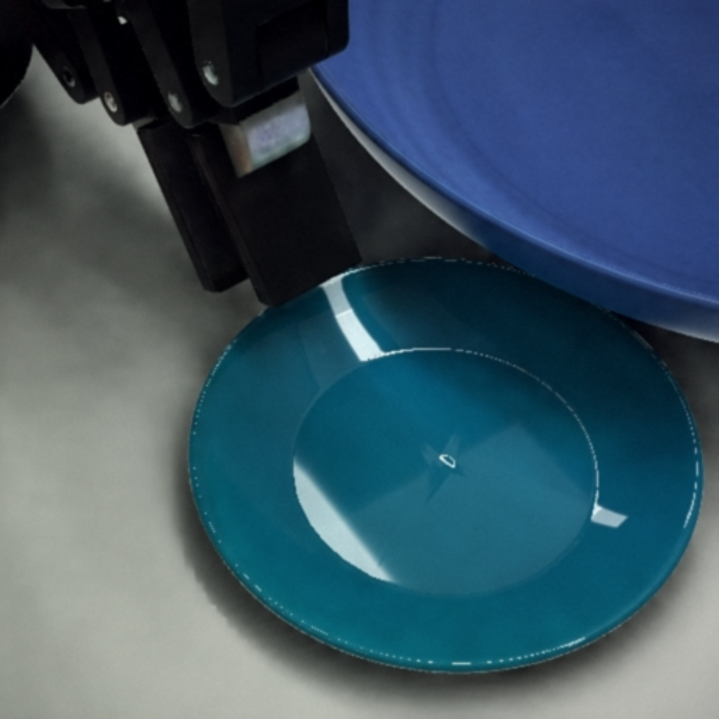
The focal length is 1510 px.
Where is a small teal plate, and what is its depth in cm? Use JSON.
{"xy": [575, 452], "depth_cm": 29.6}
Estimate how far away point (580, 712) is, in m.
0.262
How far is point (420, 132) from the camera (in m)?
0.350
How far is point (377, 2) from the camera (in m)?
0.379
